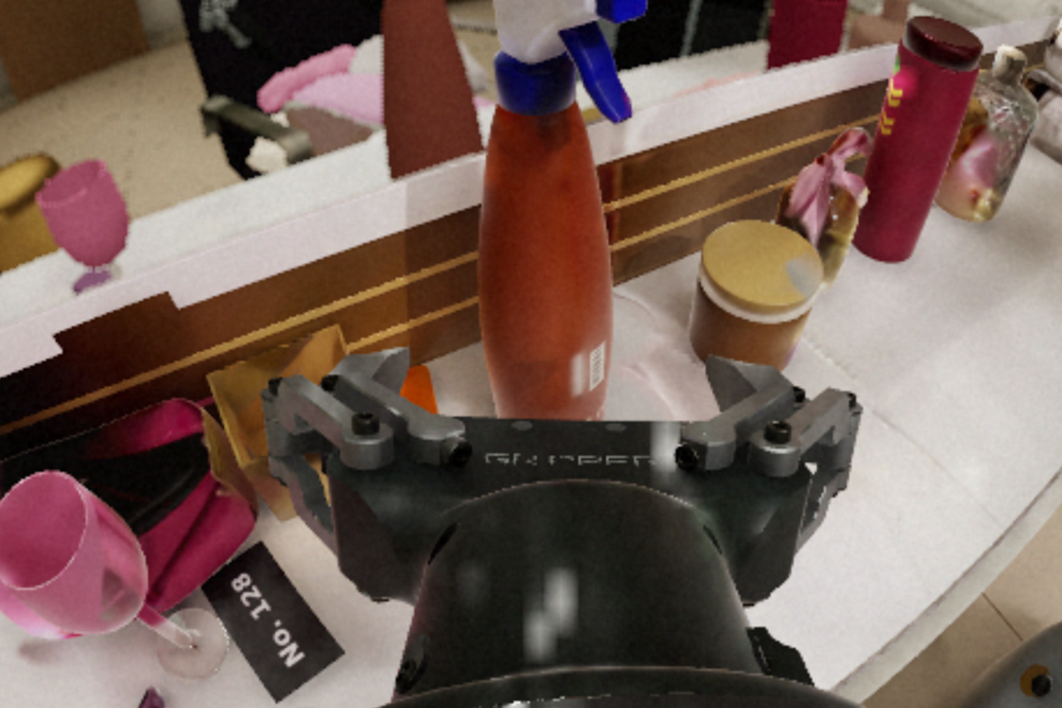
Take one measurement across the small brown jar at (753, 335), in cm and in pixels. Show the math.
Actual span ≈ 7.3 cm
Opposite edges: (689, 317), (798, 348)
Span in pixels = √((798 − 689)² + (348 − 317)²) = 113 px
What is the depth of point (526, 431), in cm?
13.6
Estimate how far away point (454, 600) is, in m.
0.071
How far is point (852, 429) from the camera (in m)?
0.148
